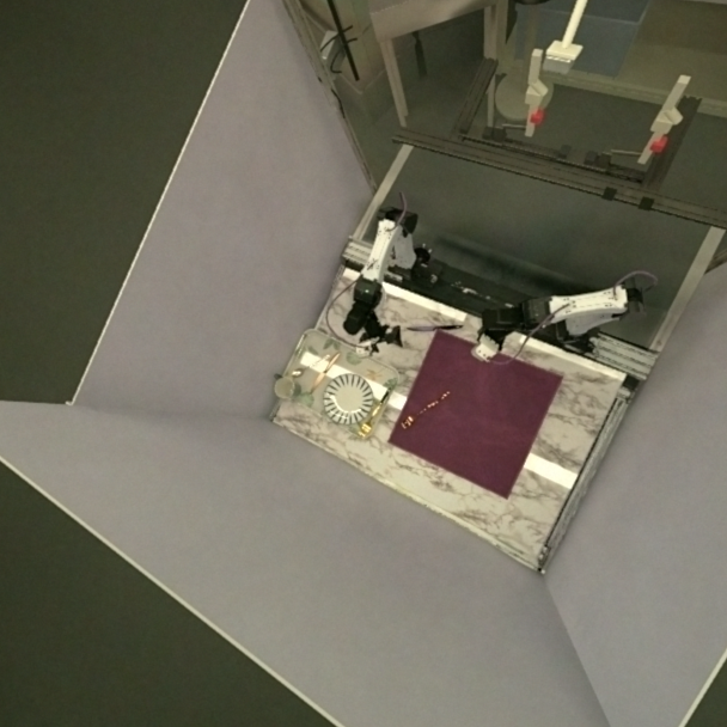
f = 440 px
**The white plate at (344,398) is how far from the camera?
A. 1.01 m
B. 1.75 m**
B

**What's the distance from my viewpoint to the white tray at (348,362)?
A. 1.78 m
B. 6.30 m
C. 3.35 m**
A

**depth from camera for the purple napkin at (496,404)
A. 1.61 m
B. 0.44 m
C. 0.84 m**
A

